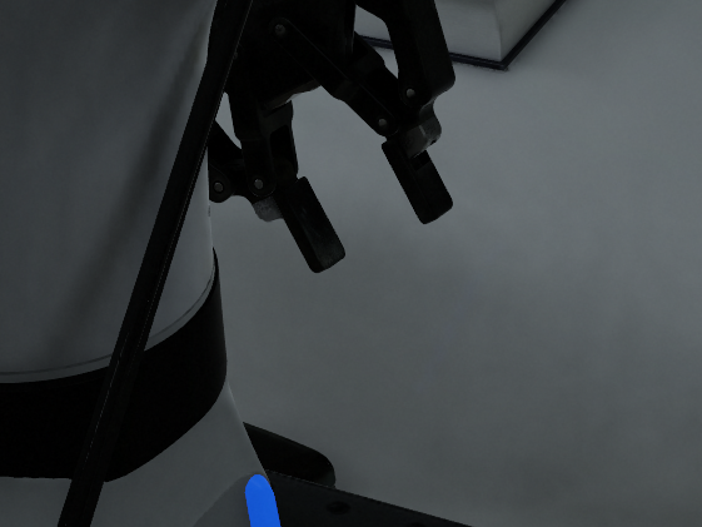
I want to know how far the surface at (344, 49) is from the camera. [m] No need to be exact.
1.8 m
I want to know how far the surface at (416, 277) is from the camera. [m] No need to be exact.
2.1 m
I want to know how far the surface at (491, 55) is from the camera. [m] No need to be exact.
2.2 m
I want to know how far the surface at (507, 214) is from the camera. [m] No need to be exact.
2.1 m
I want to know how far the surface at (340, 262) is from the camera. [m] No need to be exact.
2.1 m
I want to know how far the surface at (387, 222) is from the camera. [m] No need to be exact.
2.1 m
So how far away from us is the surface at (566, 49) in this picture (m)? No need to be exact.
2.2 m
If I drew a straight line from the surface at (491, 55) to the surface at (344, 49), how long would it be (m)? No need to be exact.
0.4 m
